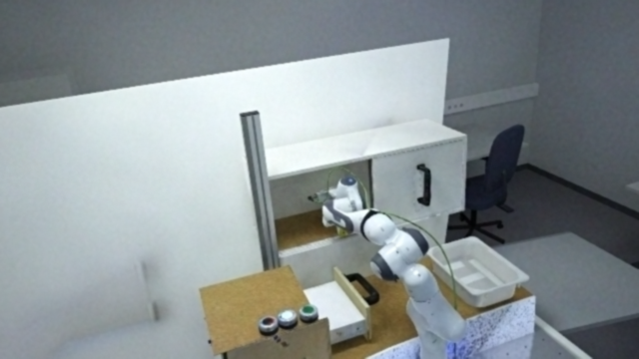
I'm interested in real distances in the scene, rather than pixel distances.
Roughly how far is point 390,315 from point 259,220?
0.707m

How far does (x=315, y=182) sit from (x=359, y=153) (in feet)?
1.318

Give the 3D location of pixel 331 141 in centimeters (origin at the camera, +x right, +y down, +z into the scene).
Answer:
(6.2, -19.0, 243.5)

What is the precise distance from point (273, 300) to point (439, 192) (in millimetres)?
993

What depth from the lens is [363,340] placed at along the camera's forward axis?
2.022 m

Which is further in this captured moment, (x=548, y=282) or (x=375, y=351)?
(x=548, y=282)

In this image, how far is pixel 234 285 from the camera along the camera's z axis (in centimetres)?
205.2

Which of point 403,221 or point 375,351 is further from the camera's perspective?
point 403,221

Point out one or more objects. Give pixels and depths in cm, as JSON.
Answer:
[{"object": "white plastic tub", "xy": [485, 285], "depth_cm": 227.7}, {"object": "white cabinet sliding door", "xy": [399, 193], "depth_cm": 233.1}, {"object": "drawer", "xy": [339, 307], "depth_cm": 205.2}]

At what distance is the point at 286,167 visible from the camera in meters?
2.148

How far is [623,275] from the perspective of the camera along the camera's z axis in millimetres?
2567

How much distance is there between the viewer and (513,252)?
9.332 ft

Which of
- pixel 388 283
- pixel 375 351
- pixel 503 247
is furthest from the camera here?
pixel 503 247

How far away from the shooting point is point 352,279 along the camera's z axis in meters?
2.179

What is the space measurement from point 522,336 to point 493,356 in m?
0.197

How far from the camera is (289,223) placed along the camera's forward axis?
248.6cm

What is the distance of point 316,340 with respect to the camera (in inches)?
72.28

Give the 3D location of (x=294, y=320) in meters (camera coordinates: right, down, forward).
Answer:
(-0.092, 0.510, 1.780)
